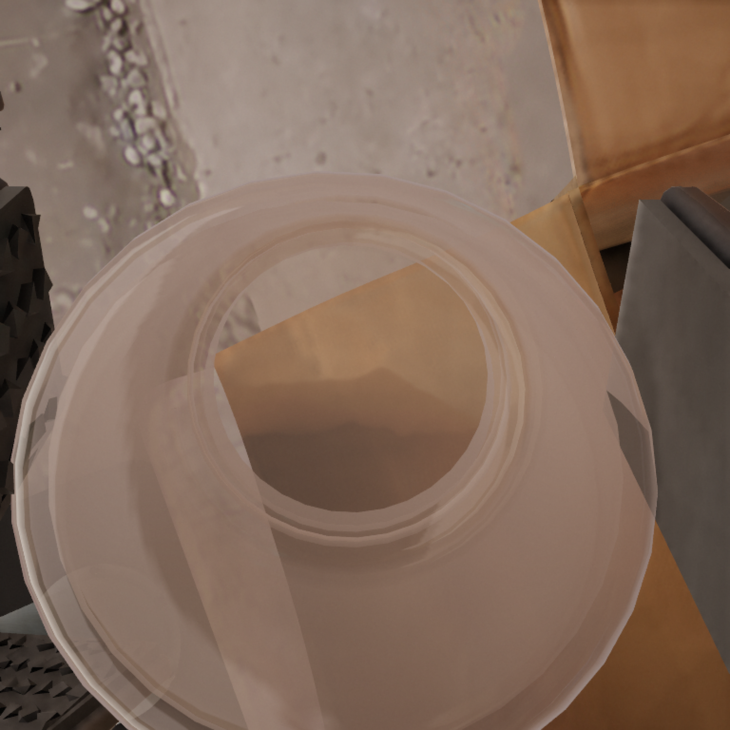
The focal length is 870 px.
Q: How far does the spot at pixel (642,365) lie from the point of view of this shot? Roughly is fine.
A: In this image, the depth of the spot at pixel (642,365) is roughly 8 centimetres.
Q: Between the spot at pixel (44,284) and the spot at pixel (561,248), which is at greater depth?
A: Between the spot at pixel (561,248) and the spot at pixel (44,284), the one that lies farther from the camera is the spot at pixel (561,248).
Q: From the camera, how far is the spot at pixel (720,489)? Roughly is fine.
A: The range from the camera to the spot at pixel (720,489) is 7 centimetres.
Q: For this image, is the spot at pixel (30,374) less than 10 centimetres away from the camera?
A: yes
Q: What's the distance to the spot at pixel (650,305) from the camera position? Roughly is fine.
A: The distance between the lens and the spot at pixel (650,305) is 8 centimetres.
